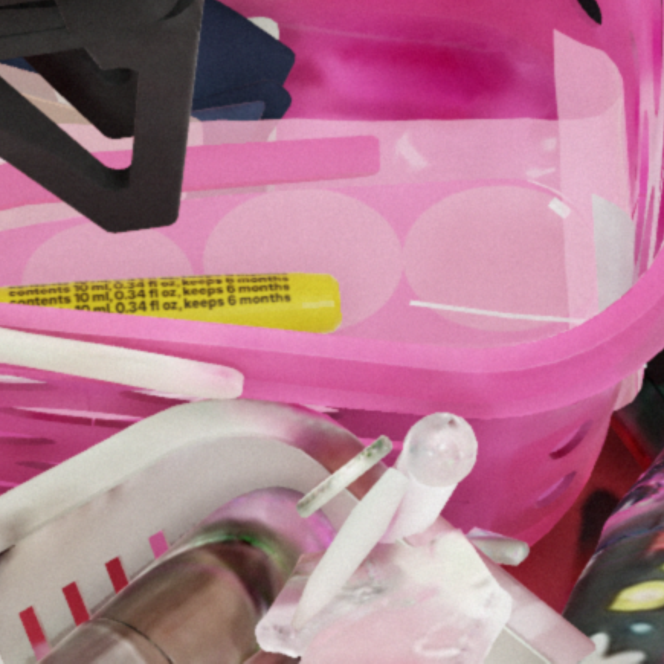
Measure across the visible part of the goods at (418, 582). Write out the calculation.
True size: about 3.4 cm
Edge pixels: (346, 519), (491, 645)
Size in the image = sqrt((491 - 346)^2 + (645 - 519)^2) = 192 px
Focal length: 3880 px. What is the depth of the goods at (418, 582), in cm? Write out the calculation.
Depth = focal length * true size / size in the image = 3880 * 3.4 / 192 = 68.7 cm
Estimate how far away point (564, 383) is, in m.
0.713
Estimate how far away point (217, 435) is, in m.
0.715
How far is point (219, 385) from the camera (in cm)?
70.9
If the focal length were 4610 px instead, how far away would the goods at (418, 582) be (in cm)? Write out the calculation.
Depth = focal length * true size / size in the image = 4610 * 3.4 / 192 = 81.6 cm
